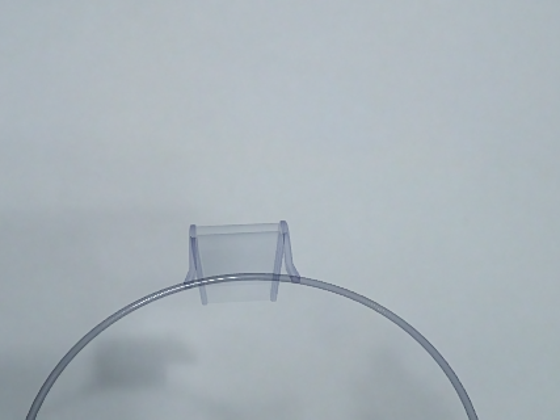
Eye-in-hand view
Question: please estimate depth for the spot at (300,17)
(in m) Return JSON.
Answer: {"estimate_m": 0.33}

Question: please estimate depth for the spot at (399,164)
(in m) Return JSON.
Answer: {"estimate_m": 0.27}

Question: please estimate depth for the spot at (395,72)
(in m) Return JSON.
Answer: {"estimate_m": 0.31}

